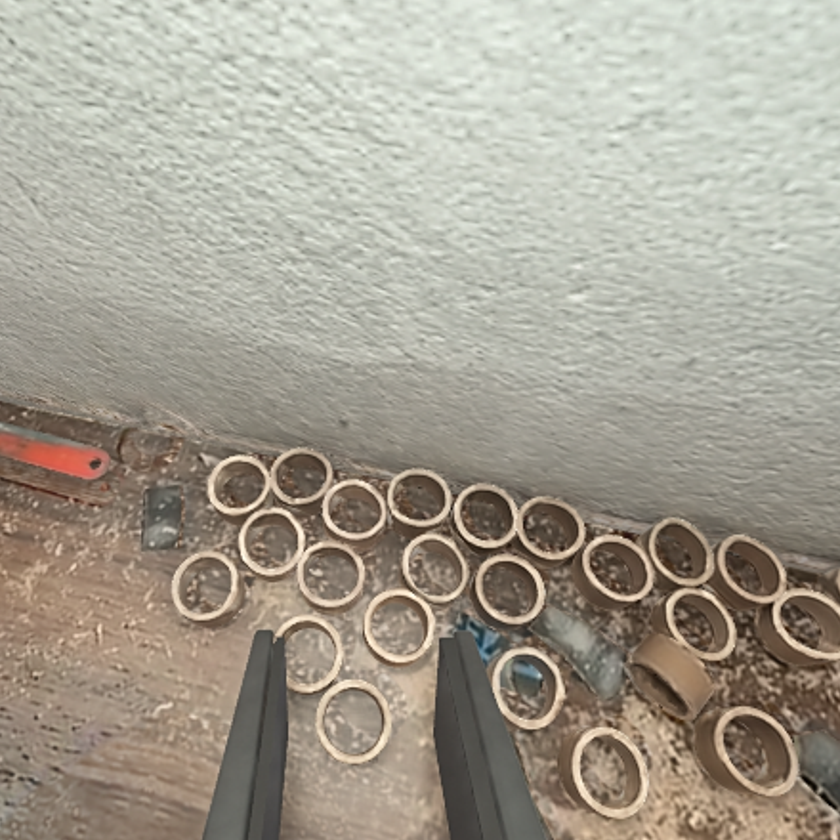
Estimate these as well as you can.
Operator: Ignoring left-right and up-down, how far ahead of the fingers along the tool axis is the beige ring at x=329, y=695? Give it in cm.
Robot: 2.6 centimetres
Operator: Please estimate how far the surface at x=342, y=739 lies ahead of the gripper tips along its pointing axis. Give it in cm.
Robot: 2.5 centimetres
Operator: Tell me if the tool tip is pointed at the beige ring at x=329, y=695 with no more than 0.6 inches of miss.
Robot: No
